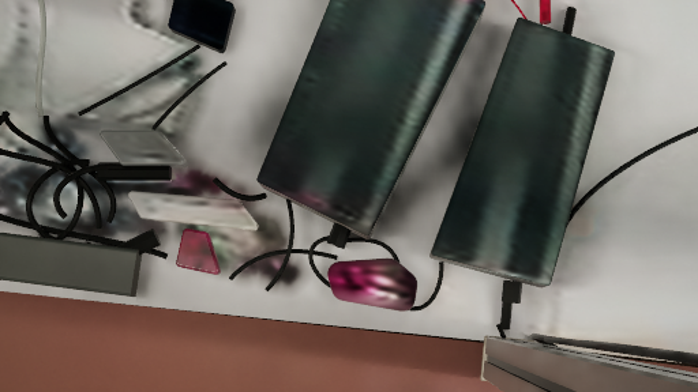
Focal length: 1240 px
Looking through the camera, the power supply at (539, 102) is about 114.8 centimeters away.
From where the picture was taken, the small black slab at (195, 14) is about 120.7 centimeters away.
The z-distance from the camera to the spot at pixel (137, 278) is 119.2 centimeters.
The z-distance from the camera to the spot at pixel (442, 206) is 119.9 centimeters.
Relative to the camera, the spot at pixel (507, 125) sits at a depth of 114.7 centimeters.
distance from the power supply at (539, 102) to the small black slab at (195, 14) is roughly 34.3 centimeters
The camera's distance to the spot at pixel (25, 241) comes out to 118.1 centimeters.
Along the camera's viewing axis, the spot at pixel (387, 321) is 118.7 centimeters out.
